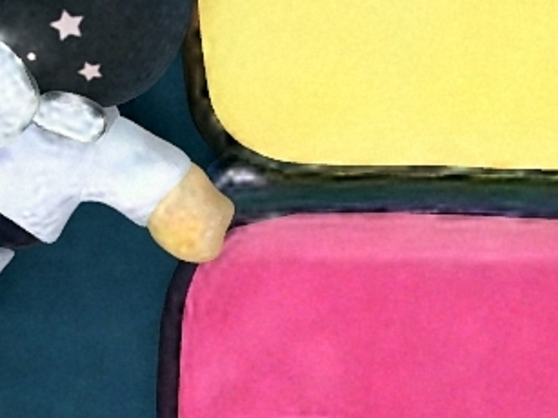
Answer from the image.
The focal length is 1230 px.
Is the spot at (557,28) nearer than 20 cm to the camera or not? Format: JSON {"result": false}
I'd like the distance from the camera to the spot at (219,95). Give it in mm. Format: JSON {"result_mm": 436}
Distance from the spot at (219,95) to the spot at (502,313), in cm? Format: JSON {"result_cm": 13.5}
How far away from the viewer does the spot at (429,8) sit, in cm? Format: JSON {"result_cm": 42.8}
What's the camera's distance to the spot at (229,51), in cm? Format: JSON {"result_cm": 43.1}
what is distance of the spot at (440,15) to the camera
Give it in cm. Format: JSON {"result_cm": 42.9}
